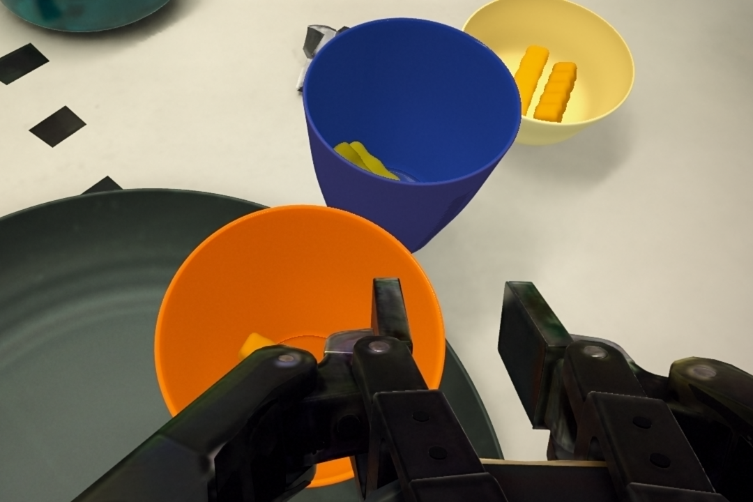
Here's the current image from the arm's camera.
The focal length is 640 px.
> pointing line of jaws within 0.038 m of the yellow food at <560, 93>
Return JSON.
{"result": false}
> pointing line of jaws within 0.03 m of point <559, 185>
Return JSON.
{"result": false}
> pointing line of jaws within 0.03 m of the blue cup at <423, 93>
Return JSON.
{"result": false}
> Work out how much the end effector should move sideways and vertically to point at point <738, 28>. Measure in meters. Return JSON. Count right and up as positive.
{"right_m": 0.196, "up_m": 0.070}
> Is point <687, 272> on the left or right of the gripper as seen in the photo? Return JSON.
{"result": "right"}
> what depth is the blue cup at <423, 93> at
Measure in meters. Return JSON.
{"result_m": 0.270}
> Is point <687, 272> beyond where the jaws end up after a 0.21 m advance along their pointing direction? Return JSON.
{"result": false}
> Would the gripper still be short of the yellow food at <560, 93> after advancing 0.34 m in the direction it points? Return JSON.
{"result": false}
